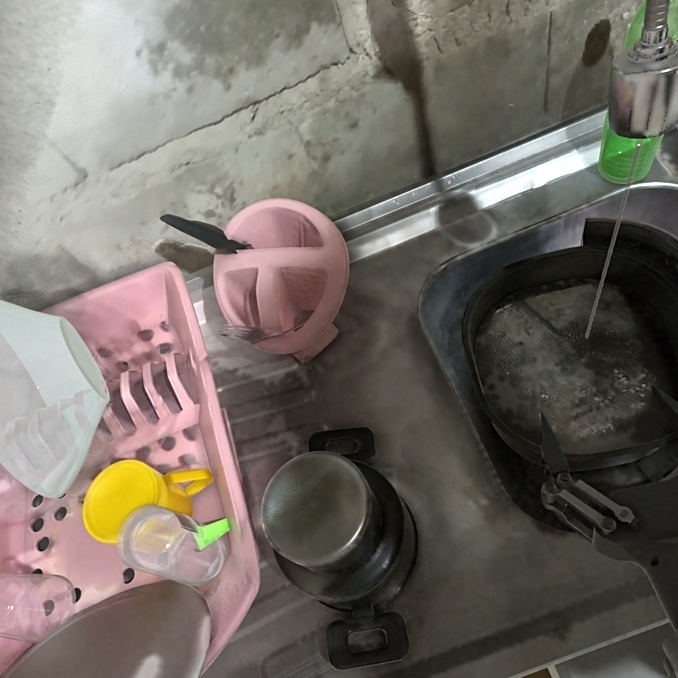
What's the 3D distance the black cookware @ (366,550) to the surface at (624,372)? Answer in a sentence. Measured in 3D, the distance from the black cookware @ (366,550) to the surface at (624,372) is 15.1 inches.
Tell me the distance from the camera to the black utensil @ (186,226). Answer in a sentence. From where the picture was taken, the black utensil @ (186,226) is about 23.1 inches away.
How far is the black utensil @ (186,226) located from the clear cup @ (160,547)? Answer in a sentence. Measured point to point, the black utensil @ (186,226) and the clear cup @ (160,547) are 12.3 inches apart.
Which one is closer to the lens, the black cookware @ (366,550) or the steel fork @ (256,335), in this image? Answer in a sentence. For the black cookware @ (366,550) versus the steel fork @ (256,335), closer to the camera is the black cookware.
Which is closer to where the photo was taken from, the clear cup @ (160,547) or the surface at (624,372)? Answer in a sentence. Measured from the camera, the closer of the clear cup @ (160,547) and the surface at (624,372) is the clear cup @ (160,547).
